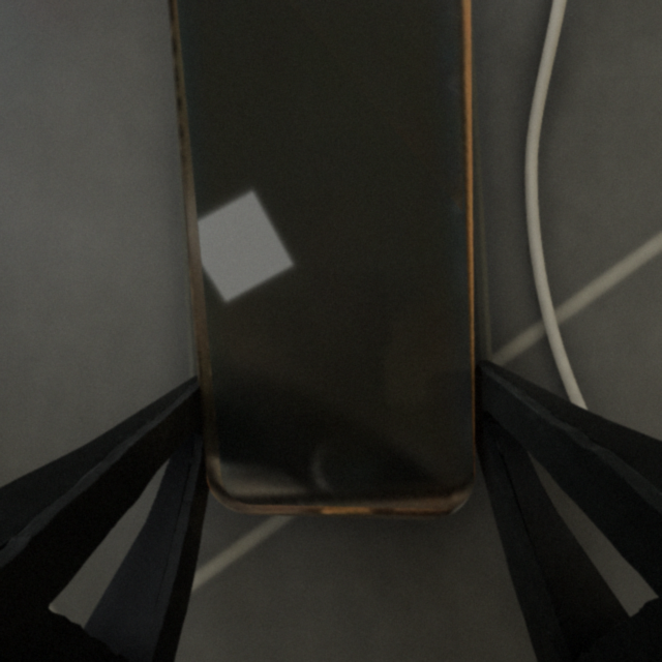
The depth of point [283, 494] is 0.088 metres.
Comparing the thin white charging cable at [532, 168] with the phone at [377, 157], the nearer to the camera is the phone.
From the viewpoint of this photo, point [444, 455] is 0.088 metres away.
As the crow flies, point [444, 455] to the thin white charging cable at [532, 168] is 0.091 metres.
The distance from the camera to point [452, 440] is 0.087 metres.
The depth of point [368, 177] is 0.085 metres.
